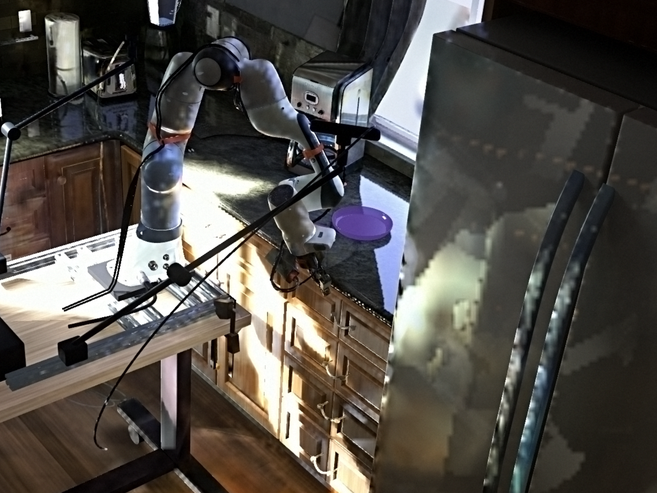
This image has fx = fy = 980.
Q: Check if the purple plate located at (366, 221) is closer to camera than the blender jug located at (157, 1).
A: Yep
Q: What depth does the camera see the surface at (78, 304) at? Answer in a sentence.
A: It's about 2.59 meters away.
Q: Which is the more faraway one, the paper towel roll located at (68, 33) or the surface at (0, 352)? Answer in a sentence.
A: The paper towel roll located at (68, 33) sits farther back.
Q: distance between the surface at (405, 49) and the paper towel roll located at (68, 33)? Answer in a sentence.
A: It's about 1.24 meters.
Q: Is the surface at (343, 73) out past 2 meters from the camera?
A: Yep
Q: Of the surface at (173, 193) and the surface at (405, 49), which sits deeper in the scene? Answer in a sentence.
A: It's the surface at (405, 49).
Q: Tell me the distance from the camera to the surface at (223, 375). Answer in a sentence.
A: It's roughly 3.41 meters from the lens.
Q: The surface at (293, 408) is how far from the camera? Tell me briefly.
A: 3.13 meters or so.
